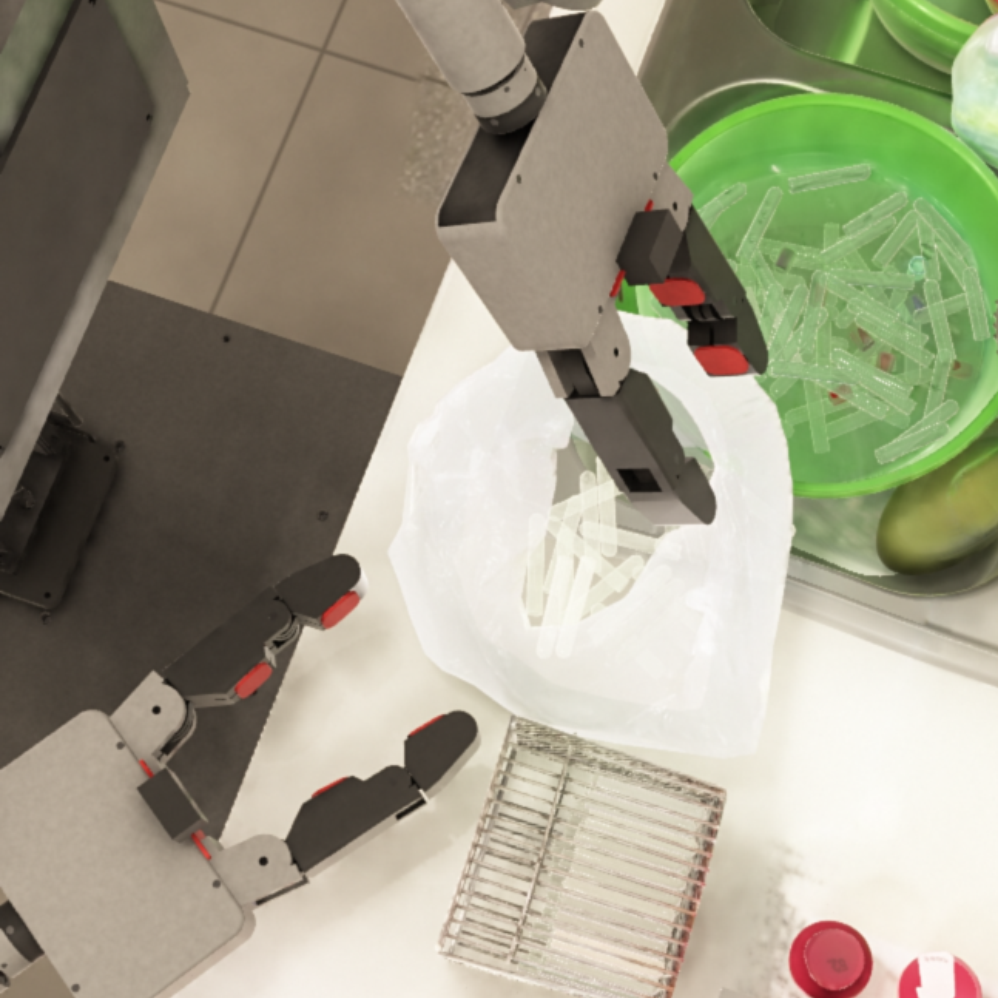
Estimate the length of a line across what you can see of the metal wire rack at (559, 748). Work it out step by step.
True size ≈ 14.8 cm
Opposite edges: (473, 834), (698, 907)
Size in the image = √((698 - 473)² + (907 - 834)²) = 237 px
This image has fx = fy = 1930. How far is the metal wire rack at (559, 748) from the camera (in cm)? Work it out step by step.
Depth = focal length · true size / size in the image = 1930 · 14.8 / 237 = 120.5 cm
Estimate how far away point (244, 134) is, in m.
2.490
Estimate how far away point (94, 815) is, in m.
1.222
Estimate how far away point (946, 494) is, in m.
1.459
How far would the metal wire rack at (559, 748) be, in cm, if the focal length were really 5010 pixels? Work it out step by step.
Depth = focal length · true size / size in the image = 5010 · 14.8 / 237 = 312.9 cm
